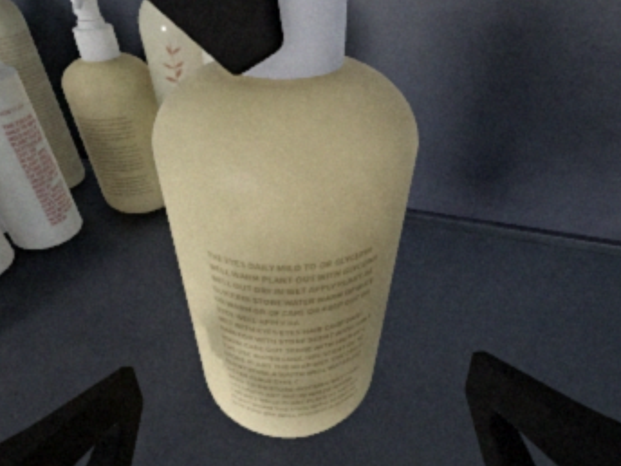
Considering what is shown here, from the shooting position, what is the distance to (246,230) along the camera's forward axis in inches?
3.87

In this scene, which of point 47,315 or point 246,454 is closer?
point 246,454

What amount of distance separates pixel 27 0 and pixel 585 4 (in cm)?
45.9

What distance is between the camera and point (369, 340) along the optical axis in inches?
5.42

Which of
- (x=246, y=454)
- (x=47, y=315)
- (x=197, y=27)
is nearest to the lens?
(x=197, y=27)

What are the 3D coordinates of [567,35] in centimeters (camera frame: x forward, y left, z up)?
(30.8, -16.7, 12.5)

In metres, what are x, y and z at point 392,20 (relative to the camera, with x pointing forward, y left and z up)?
(0.335, -0.058, 0.149)

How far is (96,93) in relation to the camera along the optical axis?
334mm

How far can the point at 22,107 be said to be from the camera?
319mm

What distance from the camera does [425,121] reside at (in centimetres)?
36.5

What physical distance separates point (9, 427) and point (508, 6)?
405 mm

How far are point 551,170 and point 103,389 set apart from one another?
362mm

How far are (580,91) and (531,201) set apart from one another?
3.45 inches

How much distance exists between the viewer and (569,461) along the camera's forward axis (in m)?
0.069

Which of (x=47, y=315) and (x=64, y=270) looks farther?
(x=64, y=270)

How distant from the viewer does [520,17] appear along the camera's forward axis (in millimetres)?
311

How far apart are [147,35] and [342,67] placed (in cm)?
27.7

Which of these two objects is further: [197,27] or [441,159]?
[441,159]

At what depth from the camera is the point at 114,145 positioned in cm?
35.7

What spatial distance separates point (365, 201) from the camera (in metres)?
0.100

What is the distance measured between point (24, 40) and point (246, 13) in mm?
390

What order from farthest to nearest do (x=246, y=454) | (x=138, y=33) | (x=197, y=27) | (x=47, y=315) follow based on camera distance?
1. (x=138, y=33)
2. (x=47, y=315)
3. (x=246, y=454)
4. (x=197, y=27)

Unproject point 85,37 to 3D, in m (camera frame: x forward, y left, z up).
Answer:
(0.332, 0.168, 0.141)
